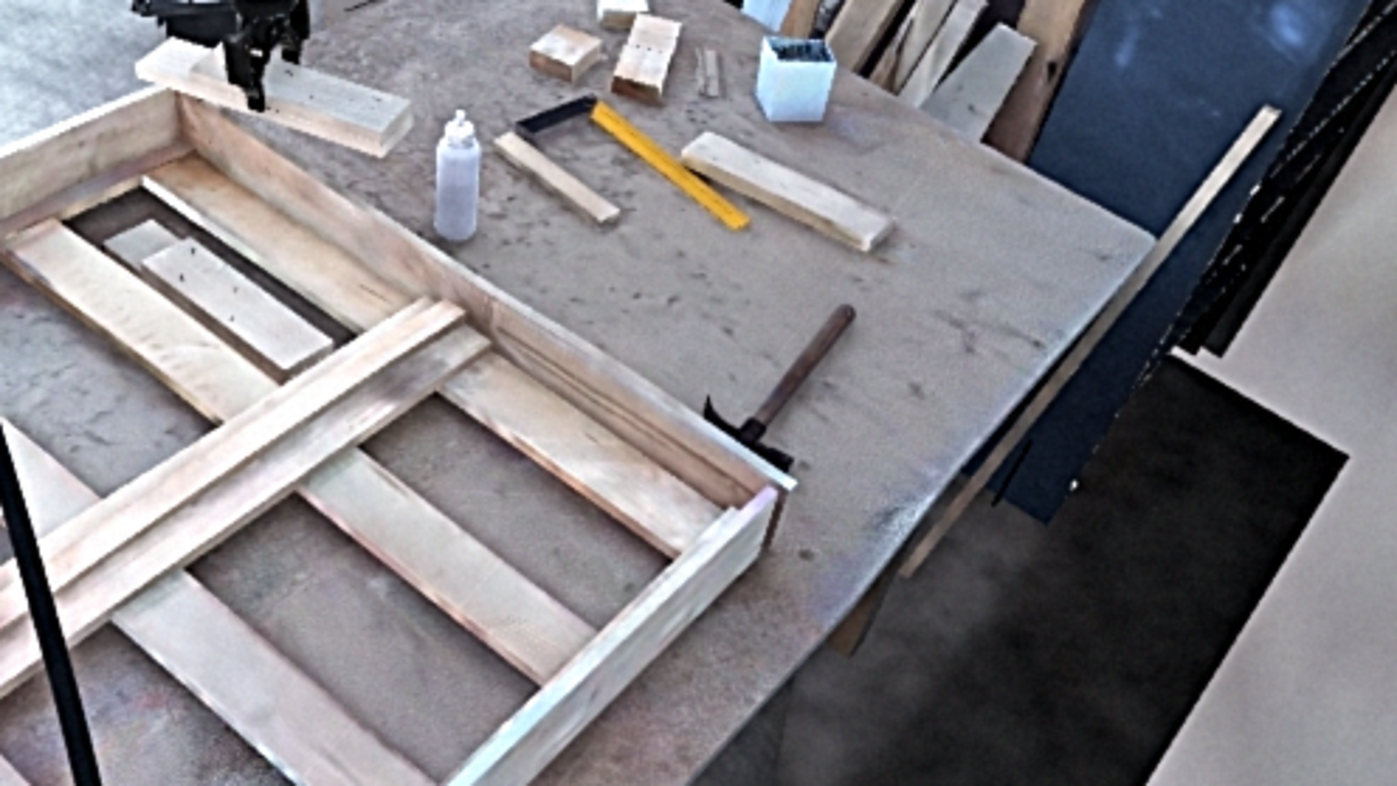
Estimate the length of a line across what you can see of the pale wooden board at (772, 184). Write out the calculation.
True span ≈ 32.4 cm
Endpoints: (690, 146), (885, 236)
Span in pixels = √((885 - 690)² + (236 - 146)²) = 215 px
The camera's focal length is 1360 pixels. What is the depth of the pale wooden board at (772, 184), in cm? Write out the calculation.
Depth = focal length · true span / span in pixels = 1360 · 32.4 / 215 = 204.9 cm
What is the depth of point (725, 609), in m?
1.52
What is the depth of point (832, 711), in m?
2.67
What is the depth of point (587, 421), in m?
1.62
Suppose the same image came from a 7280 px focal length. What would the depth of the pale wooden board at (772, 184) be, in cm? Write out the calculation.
Depth = focal length · true span / span in pixels = 7280 · 32.4 / 215 = 1097.1 cm
